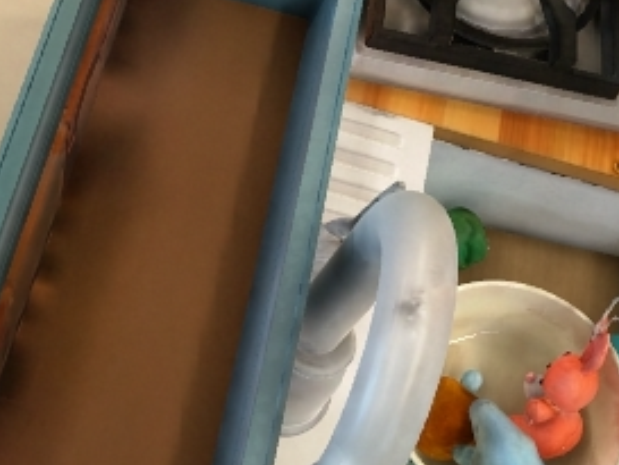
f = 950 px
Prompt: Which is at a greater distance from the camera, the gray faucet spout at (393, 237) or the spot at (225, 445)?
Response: spot at (225, 445)

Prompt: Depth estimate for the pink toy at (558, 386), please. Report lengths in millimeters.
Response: 500

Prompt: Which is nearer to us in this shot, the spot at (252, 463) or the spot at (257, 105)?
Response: spot at (252, 463)

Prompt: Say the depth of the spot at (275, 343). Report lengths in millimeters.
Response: 274

